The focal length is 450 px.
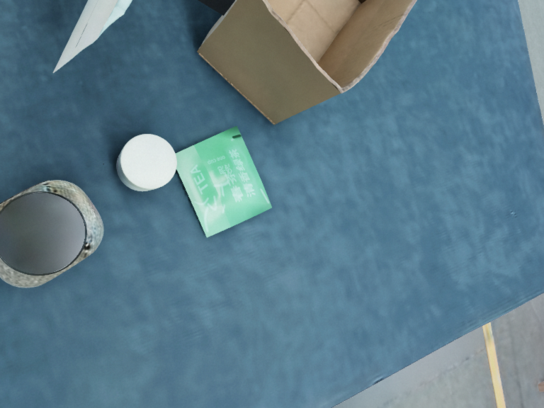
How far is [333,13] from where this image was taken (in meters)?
0.59

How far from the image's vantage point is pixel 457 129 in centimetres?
68.4

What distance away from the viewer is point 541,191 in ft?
2.49

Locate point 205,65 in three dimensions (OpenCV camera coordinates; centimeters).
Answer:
(-7.6, -15.9, 51.7)

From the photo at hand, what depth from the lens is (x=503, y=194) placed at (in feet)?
2.36

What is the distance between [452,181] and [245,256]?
347 mm

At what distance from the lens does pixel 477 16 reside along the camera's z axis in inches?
28.18

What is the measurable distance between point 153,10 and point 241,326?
1.202 ft

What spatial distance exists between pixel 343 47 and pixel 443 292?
0.38 m

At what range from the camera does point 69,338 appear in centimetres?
44.2

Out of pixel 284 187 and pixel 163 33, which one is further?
pixel 284 187

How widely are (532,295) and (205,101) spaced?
60.8 cm

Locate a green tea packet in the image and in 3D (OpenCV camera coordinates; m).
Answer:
[228, 165], at (-0.049, -0.043, 0.508)

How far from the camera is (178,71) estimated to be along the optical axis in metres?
0.50

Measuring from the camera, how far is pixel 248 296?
52.4cm

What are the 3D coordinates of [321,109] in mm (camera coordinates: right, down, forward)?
(63, -122, 581)

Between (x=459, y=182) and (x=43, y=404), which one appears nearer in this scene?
(x=43, y=404)

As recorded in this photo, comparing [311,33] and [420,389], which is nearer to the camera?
[311,33]
